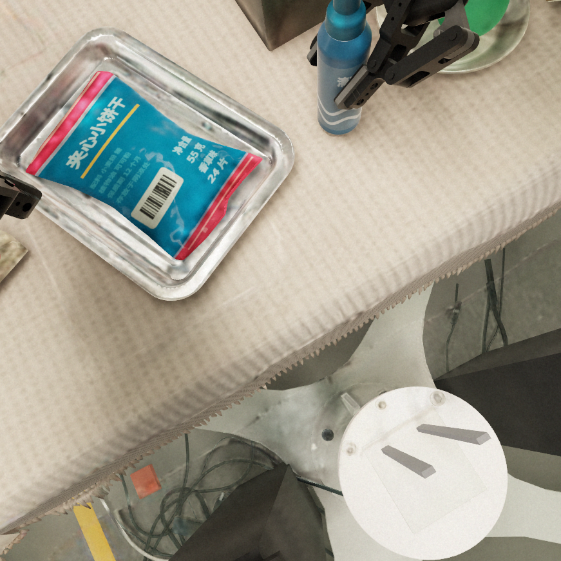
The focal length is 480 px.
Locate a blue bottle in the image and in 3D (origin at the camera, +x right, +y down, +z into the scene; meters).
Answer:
(344, 59), at (0.046, -0.159, 0.357)

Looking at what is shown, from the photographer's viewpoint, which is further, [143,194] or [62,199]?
[62,199]

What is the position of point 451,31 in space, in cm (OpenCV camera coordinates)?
(10.8, -15.7, 31.6)

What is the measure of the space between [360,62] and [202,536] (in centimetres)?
54.9

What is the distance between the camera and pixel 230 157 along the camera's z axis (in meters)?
0.434

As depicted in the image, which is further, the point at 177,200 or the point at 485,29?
the point at 485,29

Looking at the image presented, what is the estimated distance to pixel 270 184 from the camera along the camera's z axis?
42.6 cm

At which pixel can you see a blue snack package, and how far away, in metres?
(158, 196), 0.411 metres

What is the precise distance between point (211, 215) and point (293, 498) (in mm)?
505

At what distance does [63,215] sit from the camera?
43.0 cm

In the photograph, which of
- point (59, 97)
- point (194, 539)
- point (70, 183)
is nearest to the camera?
point (70, 183)

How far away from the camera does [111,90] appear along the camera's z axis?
1.500 ft

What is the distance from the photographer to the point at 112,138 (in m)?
0.425

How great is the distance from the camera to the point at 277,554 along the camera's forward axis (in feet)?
1.180

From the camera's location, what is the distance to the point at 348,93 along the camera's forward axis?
381 millimetres

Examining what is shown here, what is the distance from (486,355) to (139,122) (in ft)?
2.769

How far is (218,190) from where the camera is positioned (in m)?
0.427

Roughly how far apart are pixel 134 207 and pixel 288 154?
14.2 centimetres

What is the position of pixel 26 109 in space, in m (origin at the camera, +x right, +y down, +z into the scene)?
(-0.242, -0.162, 0.461)
